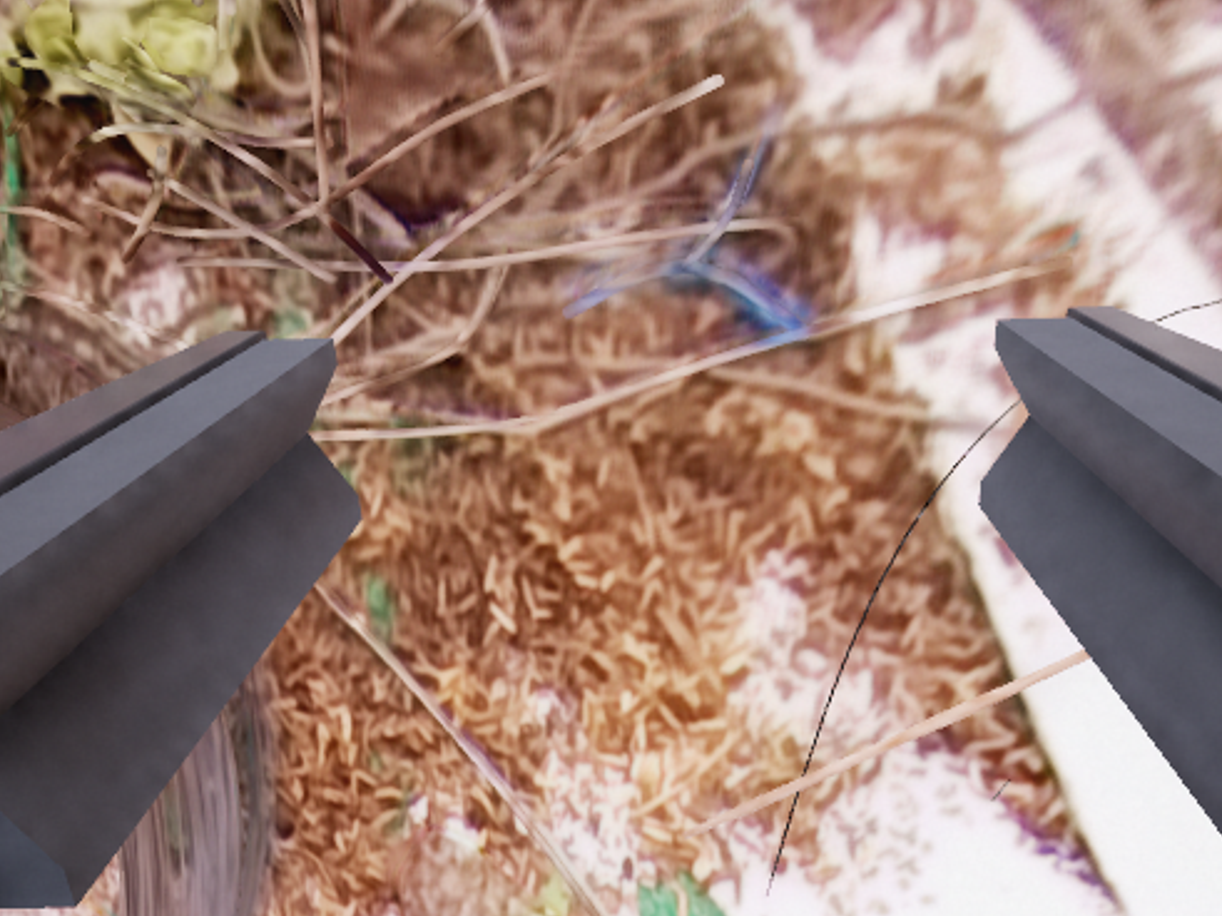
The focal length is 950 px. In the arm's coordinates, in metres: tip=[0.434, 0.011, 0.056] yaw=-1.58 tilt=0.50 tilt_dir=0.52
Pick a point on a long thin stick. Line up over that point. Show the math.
Long thin stick: pixel (892, 743)
Going straight down, the gripper lands at: (810, 456)
Gap right in the image ≈ 0.018 m
Gap up in the image ≈ -0.067 m
Image right, in the arm's axes = (cos(yaw), sin(yaw)) = (cos(-1.58), sin(-1.58)) = (-0.009, -1.000)
Image up, in the arm's axes = (-sin(yaw), cos(yaw)) = (1.000, -0.009)
Move = gap right × image right + gap up × image up = 0.018 × (-0.009, -1.000) + (-0.067) × (1.000, -0.009) = (-0.067, -0.017) m
New position = tip + move = (0.434, 0.011) + (-0.067, -0.017) = (0.367, -0.006) m
Length of the move = √((-0.067)² + (-0.017)²) = 0.069 m
Lined up to begin with (within 0.02 m)? 0.069 ≥ 0.02, so no
